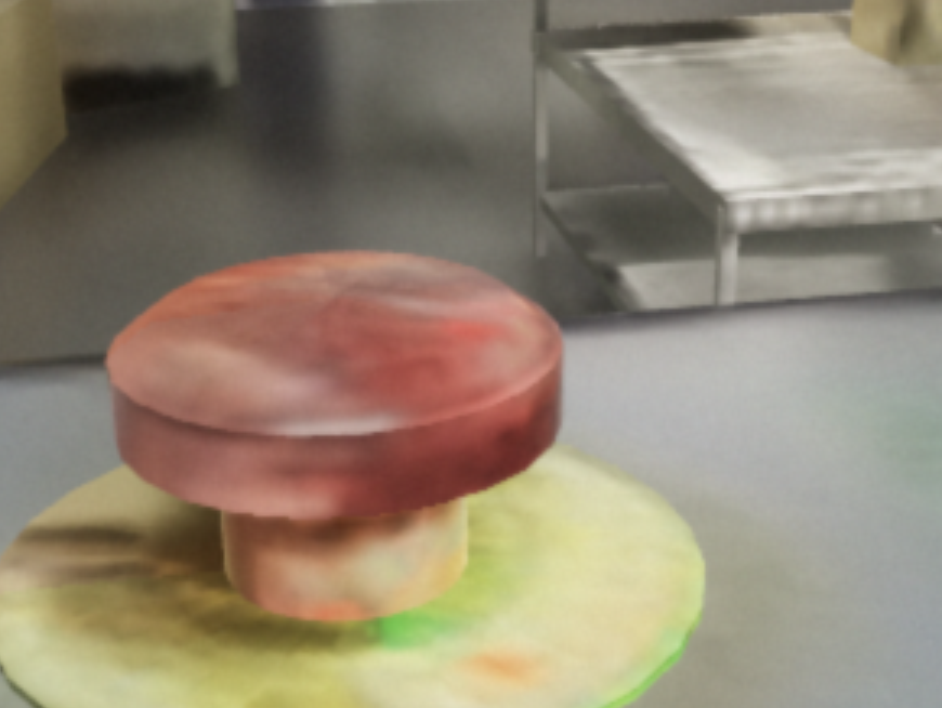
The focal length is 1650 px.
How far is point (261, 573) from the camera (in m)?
0.141
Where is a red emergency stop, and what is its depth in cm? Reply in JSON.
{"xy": [293, 378], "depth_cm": 12.6}
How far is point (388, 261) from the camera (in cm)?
15.1
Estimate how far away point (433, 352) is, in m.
0.130
